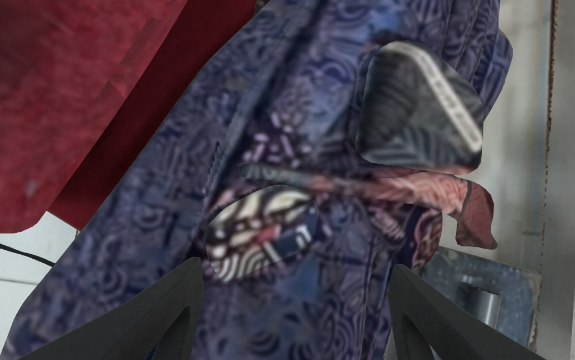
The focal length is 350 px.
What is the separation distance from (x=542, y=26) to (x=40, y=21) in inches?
17.03

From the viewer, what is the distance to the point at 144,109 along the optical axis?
9.10 inches

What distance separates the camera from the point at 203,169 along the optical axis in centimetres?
15.0

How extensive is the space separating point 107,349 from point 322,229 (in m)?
0.092

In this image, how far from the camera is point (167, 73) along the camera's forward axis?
23.3 cm

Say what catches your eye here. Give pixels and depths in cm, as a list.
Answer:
- black cable (40, 259): 100.5 cm

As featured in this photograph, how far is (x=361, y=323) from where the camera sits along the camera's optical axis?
0.471 feet

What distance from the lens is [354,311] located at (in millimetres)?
141

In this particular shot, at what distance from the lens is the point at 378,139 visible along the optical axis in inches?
5.13

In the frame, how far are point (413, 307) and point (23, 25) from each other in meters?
0.169

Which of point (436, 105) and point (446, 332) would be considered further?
point (436, 105)

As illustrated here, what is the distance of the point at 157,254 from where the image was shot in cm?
14.0

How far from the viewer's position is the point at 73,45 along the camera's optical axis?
143 mm

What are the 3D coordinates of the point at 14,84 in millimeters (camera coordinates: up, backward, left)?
(38, -141, 109)

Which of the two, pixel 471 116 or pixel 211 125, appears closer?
pixel 471 116

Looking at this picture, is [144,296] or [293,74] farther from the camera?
[293,74]

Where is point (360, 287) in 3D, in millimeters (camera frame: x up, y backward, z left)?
(-44, -145, -30)

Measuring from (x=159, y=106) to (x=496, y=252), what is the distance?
1.074 feet
